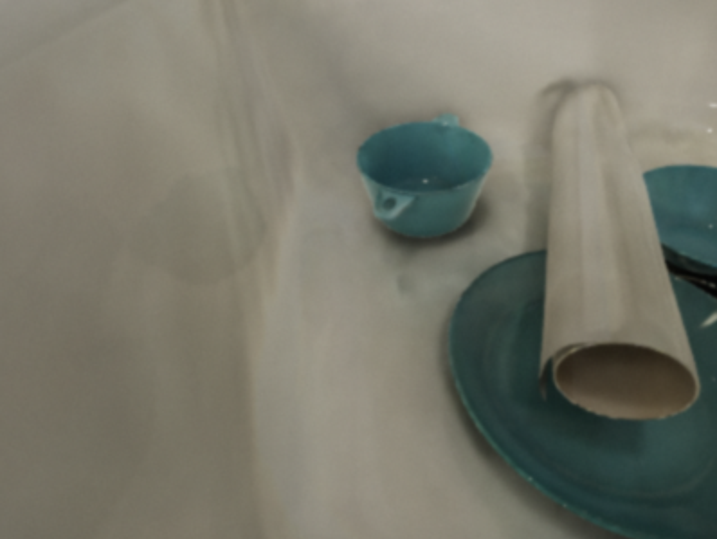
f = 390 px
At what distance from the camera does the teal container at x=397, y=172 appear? approximately 32 centimeters
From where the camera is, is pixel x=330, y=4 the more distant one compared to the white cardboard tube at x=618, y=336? yes
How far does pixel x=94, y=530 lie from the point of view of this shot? approximately 8 centimeters
